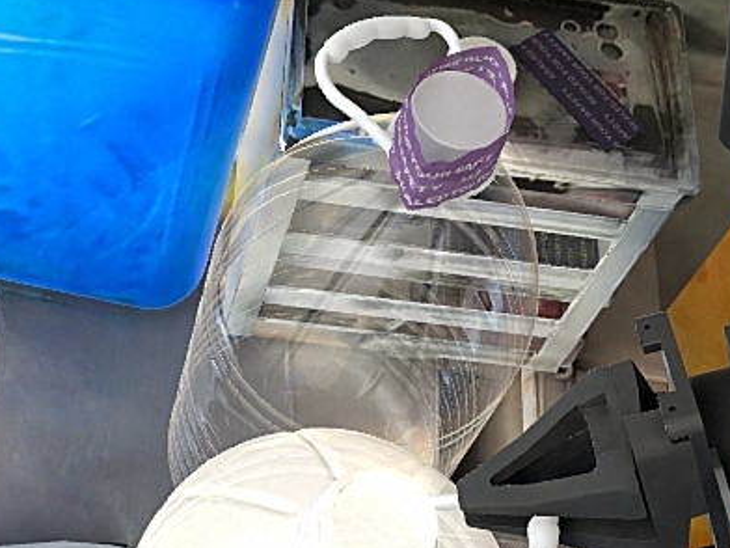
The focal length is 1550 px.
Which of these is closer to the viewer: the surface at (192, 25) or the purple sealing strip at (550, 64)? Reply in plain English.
The surface at (192, 25).

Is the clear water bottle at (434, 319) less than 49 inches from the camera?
Yes

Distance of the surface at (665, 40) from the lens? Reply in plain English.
The surface at (665, 40) sits about 41.4 inches away.

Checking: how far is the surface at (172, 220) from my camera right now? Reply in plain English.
Its depth is about 39.5 inches.

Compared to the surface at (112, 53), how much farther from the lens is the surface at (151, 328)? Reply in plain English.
Estimated 10.6 inches.

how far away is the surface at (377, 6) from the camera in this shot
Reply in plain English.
It's 39.9 inches away.

